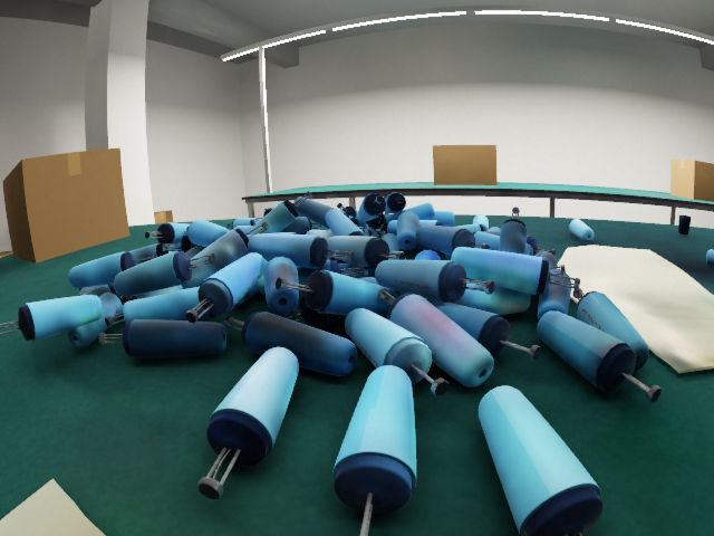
what's the real distance the light blue cylinder at <273, 381> to the spot at <503, 467>
Measure in centimeters. Answer: approximately 13.1 cm
Which is at less depth: the light blue cylinder at <273, 381> or the dark blue cylinder at <328, 356>? Answer: the light blue cylinder
Estimate depth: the spot at <503, 467>. Measure in centimeters. Answer: approximately 12.5 cm
Out of the spot at <444, 306> and the spot at <441, 256>, which is closer in? Answer: the spot at <444, 306>
Estimate the distance from the camera to the spot at <25, 432>. Measure in centimeters. Answer: approximately 15.1 cm
Depth of the spot at <254, 480> from the viewer? Measure in centimeters. Answer: approximately 15.0 cm
